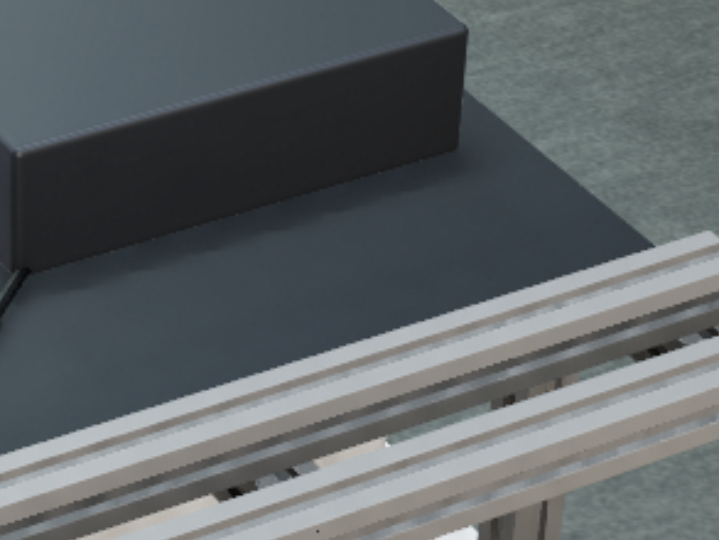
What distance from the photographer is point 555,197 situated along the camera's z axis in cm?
154.1

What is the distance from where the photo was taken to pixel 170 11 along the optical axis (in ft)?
5.011

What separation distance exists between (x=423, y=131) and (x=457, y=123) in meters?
0.020

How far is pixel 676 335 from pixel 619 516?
1173 mm

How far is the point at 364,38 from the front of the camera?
1.516 meters

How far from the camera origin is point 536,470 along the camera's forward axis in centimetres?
135.3

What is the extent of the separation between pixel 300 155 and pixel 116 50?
98 mm

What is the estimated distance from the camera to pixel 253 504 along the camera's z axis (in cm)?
129.6

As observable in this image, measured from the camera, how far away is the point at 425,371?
1381 millimetres

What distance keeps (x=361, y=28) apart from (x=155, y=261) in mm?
150

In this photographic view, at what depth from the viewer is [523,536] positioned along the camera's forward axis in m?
1.638

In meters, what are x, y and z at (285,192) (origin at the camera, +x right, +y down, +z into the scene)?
(-0.034, -0.036, 1.519)

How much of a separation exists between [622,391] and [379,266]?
0.507 ft

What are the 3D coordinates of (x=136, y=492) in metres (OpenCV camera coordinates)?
(-0.091, 0.091, 1.330)

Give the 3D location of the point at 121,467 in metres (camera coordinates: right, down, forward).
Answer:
(-0.096, 0.079, 1.312)

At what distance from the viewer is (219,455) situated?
1346 mm

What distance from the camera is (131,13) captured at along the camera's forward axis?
1523mm
